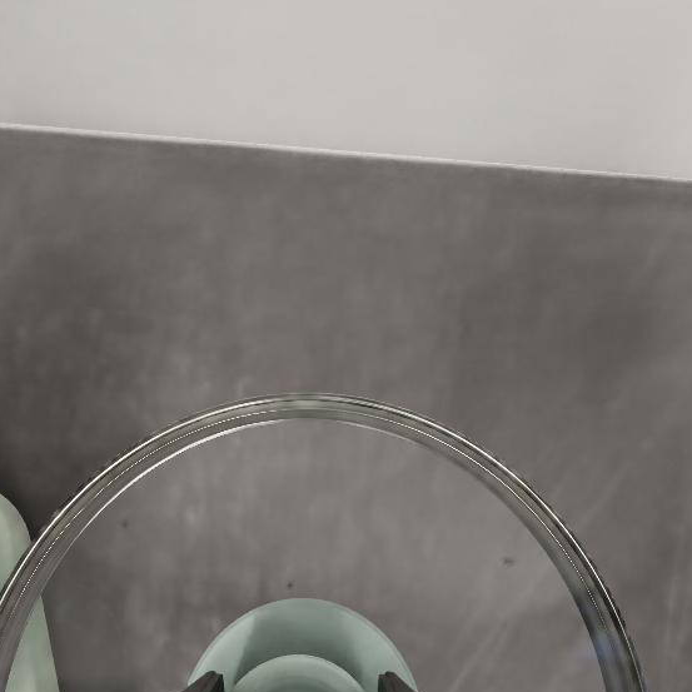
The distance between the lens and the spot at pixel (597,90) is 405 millimeters.
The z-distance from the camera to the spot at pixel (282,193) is 445 millimeters.
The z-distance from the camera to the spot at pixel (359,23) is 371 millimeters.
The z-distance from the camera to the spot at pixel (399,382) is 386 millimeters.
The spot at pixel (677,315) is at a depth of 416 millimeters.
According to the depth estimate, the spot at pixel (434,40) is 379 millimeters from the camera.
